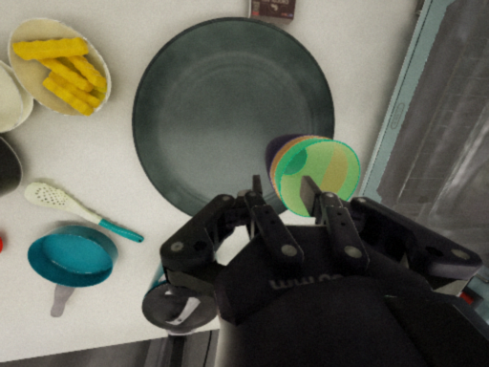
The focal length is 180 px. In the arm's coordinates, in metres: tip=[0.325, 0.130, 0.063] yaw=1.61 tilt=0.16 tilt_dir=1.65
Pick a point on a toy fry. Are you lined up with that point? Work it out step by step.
Toy fry: at (50, 82)
Where the gripper would land: (277, 181)
Error right in the image ≈ -0.225 m
Error up in the image ≈ 0.089 m
Image right, in the arm's axes = (cos(yaw), sin(yaw)) = (cos(1.61), sin(1.61)) = (-0.039, 0.999)
Image up, in the arm's axes = (-sin(yaw), cos(yaw)) = (-0.999, -0.039)
Move = error right × image right + error up × image up = -0.225 × (-0.039, 0.999) + 0.089 × (-0.999, -0.039) = (-0.080, -0.228) m
Target = tip + move = (0.325, 0.130) + (-0.080, -0.228) = (0.245, -0.098) m
Length of the move = √((-0.080)² + (-0.228)²) = 0.242 m
Lined up (within 0.02 m)? 0.242 ≥ 0.02, so no
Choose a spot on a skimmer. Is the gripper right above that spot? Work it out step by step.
Skimmer: at (79, 209)
Where the gripper would land: (277, 181)
Error right in the image ≈ -0.266 m
Error up in the image ≈ -0.075 m
Image right, in the arm's axes = (cos(yaw), sin(yaw)) = (cos(1.61), sin(1.61)) = (-0.039, 0.999)
Image up, in the arm's axes = (-sin(yaw), cos(yaw)) = (-0.999, -0.039)
Move = error right × image right + error up × image up = -0.266 × (-0.039, 0.999) + (-0.075) × (-0.999, -0.039) = (0.085, -0.263) m
Target = tip + move = (0.325, 0.130) + (0.085, -0.263) = (0.410, -0.133) m
Length of the move = √(0.085² + (-0.263)²) = 0.276 m
Lined up (within 0.02 m)? 0.276 ≥ 0.02, so no
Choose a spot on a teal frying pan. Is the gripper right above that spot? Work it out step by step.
Teal frying pan: at (95, 258)
Where the gripper would land: (277, 181)
Error right in the image ≈ -0.280 m
Error up in the image ≈ -0.176 m
Image right, in the arm's axes = (cos(yaw), sin(yaw)) = (cos(1.61), sin(1.61)) = (-0.039, 0.999)
Image up, in the arm's axes = (-sin(yaw), cos(yaw)) = (-0.999, -0.039)
Move = error right × image right + error up × image up = -0.280 × (-0.039, 0.999) + (-0.176) × (-0.999, -0.039) = (0.187, -0.273) m
Target = tip + move = (0.325, 0.130) + (0.187, -0.273) = (0.512, -0.143) m
Length of the move = √(0.187² + (-0.273)²) = 0.331 m
Lined up (within 0.02 m)? 0.331 ≥ 0.02, so no
